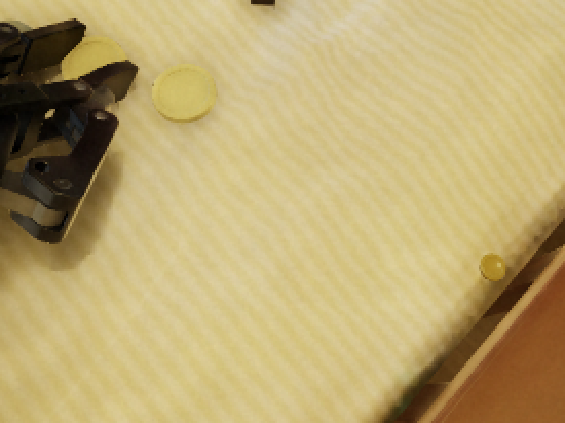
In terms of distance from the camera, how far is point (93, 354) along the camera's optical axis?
0.298m

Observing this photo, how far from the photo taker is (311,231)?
1.069 feet

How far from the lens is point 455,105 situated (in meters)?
0.346

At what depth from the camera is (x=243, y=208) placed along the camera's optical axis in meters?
0.327

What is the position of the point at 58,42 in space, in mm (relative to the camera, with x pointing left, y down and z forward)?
(107, -82, 329)

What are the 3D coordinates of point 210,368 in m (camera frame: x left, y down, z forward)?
(0.030, 0.067, 0.301)

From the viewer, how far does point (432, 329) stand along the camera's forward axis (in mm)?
321

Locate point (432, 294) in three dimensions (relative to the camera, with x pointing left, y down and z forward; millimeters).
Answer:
(-73, 40, 325)

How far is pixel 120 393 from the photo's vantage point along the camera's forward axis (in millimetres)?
295

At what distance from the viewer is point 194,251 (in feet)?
1.039

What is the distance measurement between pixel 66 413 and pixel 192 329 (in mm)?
59

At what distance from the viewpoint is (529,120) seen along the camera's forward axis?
350 millimetres

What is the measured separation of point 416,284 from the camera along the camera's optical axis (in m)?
0.325
